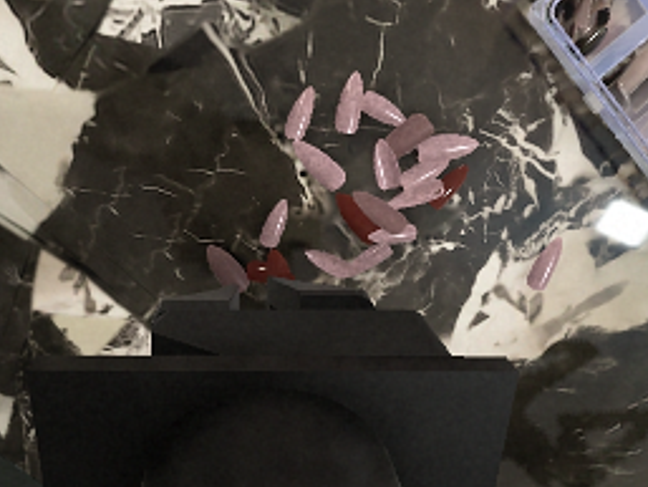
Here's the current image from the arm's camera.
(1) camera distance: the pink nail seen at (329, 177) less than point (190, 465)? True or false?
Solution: False
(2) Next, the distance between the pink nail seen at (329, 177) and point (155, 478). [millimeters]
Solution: 143 mm
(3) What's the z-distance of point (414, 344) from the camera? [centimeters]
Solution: 12.5 cm
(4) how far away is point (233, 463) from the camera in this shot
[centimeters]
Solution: 9.1 cm
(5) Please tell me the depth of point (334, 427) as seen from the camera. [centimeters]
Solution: 10.5 cm
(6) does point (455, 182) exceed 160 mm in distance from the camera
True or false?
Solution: True
